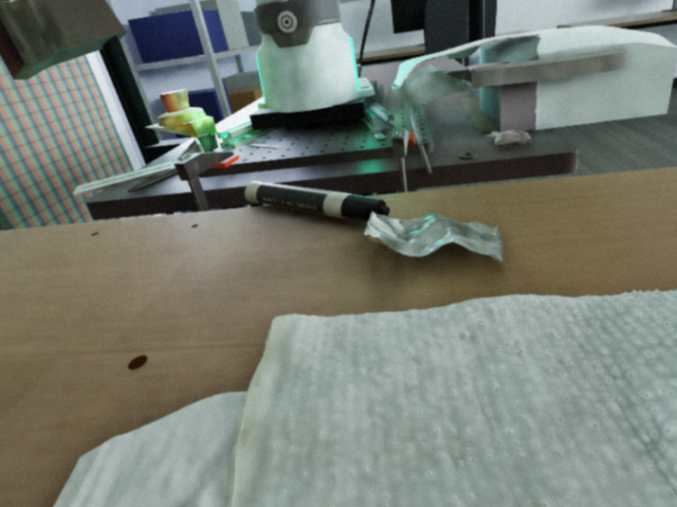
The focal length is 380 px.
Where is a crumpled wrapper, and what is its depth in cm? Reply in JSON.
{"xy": [385, 231], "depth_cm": 20.9}
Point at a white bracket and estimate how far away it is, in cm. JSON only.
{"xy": [117, 179], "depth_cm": 52.4}
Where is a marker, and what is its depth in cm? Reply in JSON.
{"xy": [293, 193], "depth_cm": 26.5}
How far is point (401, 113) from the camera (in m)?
0.604
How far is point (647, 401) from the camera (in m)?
0.102
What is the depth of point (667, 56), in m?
0.436
